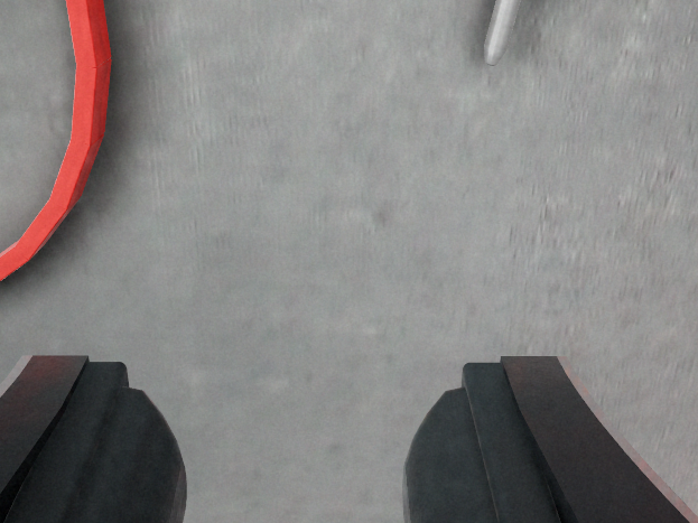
Estimate the distance that separates the pin at (494, 52) and the spot at pixel (170, 119). Give it in centimetres. Roughly is fine. Tell me briefly.
Looks like 6 cm.
how far between the spot at pixel (221, 177) and the red ring at (95, 58)
Give it in centimetres. Roughly is fine. Tell me briefly.
approx 3 cm
Which sits closer to the camera, the spot at pixel (651, 151) or the spot at pixel (531, 431), in this frame? Answer in a sentence.
It looks like the spot at pixel (531, 431) is nearer.
Kindly provide the distance between the spot at pixel (675, 253) and the spot at pixel (531, 431). Give it in centimetres. Roughly is fine. Tell me briefly.
Somewhere around 10 cm.
So how far is the spot at pixel (123, 398) from the spot at pixel (570, 428) (centimetres)? Roughly is fine. Tell me briefly.
Around 4 cm, point to point.
Looking at this photo, what's the depth of the red ring at (95, 58) (centimetres)? Roughly is fine. Answer in a sentence.
I'd estimate 15 cm.
depth check: the spot at pixel (170, 119) beyond the spot at pixel (123, 398)? Return a boolean.
true
